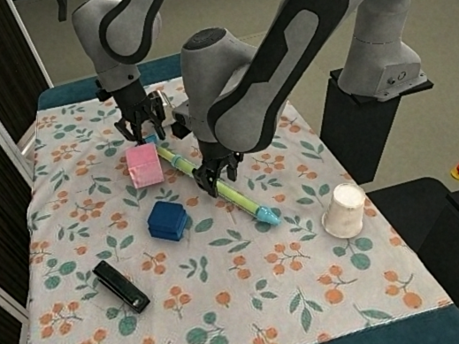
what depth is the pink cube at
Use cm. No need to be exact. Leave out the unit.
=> 83
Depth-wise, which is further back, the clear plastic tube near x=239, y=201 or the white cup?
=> clear plastic tube
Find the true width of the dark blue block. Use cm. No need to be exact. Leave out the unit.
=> 8
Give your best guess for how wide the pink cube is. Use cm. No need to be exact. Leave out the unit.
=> 7
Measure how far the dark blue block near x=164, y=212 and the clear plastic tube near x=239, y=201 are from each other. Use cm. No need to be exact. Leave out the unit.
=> 16
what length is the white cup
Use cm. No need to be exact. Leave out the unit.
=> 11
